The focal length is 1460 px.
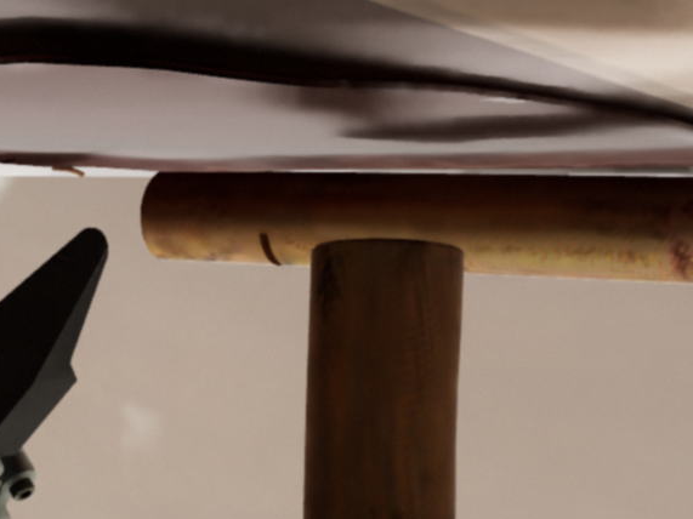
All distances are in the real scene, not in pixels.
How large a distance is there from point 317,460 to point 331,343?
0.017m

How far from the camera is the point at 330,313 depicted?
0.213 metres

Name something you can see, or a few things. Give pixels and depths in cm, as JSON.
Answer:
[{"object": "thin flat sheet", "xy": [386, 132], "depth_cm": 21.4}]

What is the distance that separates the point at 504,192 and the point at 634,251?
1.28 inches

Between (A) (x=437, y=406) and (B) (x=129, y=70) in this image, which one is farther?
(A) (x=437, y=406)

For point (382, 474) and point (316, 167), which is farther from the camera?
point (316, 167)

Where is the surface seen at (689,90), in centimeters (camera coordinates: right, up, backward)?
(3.8, 1.9, -16.1)

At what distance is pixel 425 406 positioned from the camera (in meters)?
0.210

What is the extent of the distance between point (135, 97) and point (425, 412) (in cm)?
6.6

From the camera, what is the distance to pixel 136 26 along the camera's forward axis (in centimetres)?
12.8

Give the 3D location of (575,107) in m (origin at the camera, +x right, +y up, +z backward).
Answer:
(0.027, 0.018, -0.174)

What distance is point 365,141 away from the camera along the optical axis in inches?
9.13

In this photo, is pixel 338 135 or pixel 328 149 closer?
pixel 338 135

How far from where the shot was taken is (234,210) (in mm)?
353

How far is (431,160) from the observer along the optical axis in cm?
26.4

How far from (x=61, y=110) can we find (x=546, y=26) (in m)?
0.093

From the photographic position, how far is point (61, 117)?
0.671 feet

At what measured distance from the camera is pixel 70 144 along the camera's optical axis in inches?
10.55
